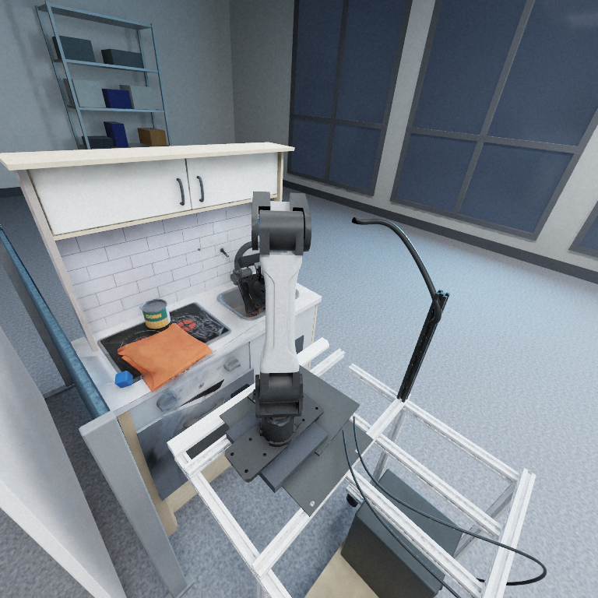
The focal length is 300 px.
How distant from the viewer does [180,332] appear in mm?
773

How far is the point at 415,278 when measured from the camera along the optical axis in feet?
8.262

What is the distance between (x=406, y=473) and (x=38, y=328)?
5.075ft

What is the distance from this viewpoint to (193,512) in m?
1.008

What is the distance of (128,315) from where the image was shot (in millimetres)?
817

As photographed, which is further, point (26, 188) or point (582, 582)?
point (582, 582)

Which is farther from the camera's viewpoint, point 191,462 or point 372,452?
point 372,452

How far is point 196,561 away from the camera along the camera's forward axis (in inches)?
35.55

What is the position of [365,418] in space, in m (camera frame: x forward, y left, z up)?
(1.356, -0.299, -0.538)

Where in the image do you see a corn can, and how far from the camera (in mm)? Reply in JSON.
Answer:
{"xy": [163, 316], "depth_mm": 791}

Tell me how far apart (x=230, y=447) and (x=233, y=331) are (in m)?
0.333

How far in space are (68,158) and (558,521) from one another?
5.744ft

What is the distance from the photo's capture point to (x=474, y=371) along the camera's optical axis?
165.4 cm

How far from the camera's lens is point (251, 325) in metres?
0.840

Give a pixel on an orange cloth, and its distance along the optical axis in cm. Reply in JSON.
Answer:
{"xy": [155, 367], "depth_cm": 67.2}

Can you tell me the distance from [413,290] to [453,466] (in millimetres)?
1397

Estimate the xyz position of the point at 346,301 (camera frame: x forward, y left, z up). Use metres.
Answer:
(2.150, -0.341, -0.019)

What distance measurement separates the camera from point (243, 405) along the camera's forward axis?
652 mm

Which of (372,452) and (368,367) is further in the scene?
(368,367)
